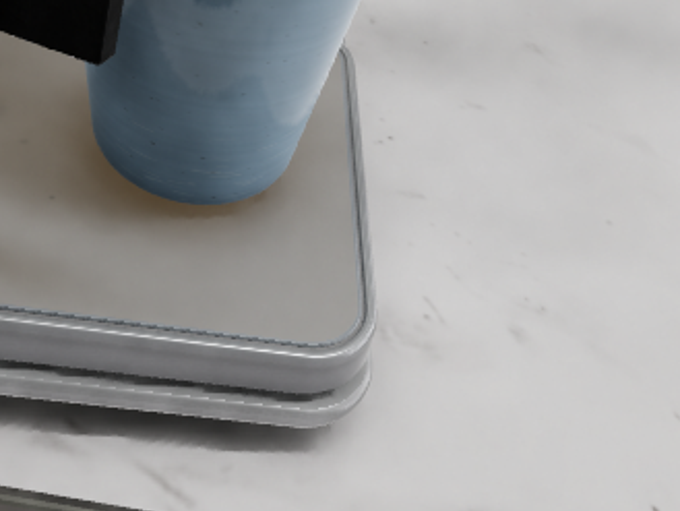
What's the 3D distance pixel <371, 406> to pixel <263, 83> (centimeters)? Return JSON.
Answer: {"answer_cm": 10.2}
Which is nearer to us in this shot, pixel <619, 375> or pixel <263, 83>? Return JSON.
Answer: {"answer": "pixel <263, 83>"}
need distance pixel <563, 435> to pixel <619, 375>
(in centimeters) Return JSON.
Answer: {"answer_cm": 3.6}
